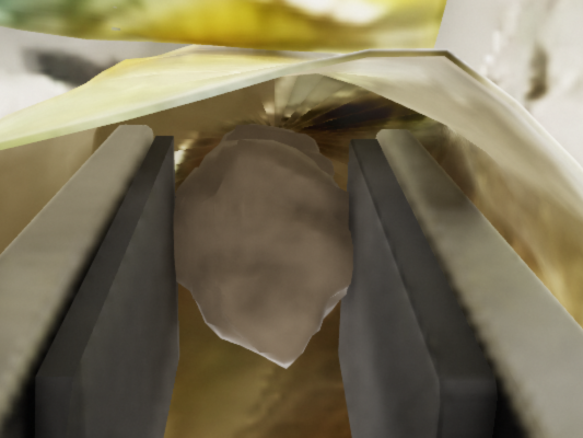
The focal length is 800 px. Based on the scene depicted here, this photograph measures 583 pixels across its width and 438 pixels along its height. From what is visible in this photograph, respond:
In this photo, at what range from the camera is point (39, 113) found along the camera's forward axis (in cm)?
7.4

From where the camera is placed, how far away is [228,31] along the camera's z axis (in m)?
0.136

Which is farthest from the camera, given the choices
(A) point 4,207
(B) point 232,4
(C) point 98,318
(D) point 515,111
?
(B) point 232,4

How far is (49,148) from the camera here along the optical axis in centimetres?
12.3

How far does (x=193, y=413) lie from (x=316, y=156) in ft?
0.179

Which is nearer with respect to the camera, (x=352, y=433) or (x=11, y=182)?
(x=352, y=433)

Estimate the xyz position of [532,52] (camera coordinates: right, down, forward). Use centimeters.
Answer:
(5.0, -3.5, 16.6)

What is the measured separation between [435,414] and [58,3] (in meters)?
0.109

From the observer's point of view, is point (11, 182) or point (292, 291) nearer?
point (292, 291)

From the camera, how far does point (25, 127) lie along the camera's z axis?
0.209 feet

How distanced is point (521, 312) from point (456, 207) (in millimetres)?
19

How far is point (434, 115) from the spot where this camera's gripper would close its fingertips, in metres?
0.034

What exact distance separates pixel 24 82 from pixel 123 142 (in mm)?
91

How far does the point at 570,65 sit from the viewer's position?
16.7cm

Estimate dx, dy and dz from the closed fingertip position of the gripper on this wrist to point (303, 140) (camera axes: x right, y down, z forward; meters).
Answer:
(0.006, -0.019, 0.058)

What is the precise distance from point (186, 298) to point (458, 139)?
2.35 inches

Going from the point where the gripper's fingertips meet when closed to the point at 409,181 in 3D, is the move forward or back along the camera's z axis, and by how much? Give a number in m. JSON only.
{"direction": "back", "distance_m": 0.022}

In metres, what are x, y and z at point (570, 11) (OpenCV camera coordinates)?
(0.057, -0.043, 0.165)

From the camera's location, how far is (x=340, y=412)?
0.389 ft

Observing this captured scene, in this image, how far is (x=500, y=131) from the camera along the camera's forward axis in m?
0.083

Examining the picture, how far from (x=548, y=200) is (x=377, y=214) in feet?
0.144

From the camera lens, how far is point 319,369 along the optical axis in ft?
0.422

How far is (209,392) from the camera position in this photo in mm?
122

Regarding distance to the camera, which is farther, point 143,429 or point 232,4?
point 232,4

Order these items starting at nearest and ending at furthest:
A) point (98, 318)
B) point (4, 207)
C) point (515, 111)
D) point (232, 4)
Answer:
point (98, 318)
point (515, 111)
point (4, 207)
point (232, 4)

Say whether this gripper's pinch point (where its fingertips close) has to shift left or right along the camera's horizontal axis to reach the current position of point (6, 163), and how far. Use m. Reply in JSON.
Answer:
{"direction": "left", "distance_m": 0.035}

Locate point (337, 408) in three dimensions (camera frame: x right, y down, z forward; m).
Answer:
(0.007, 0.028, 0.119)
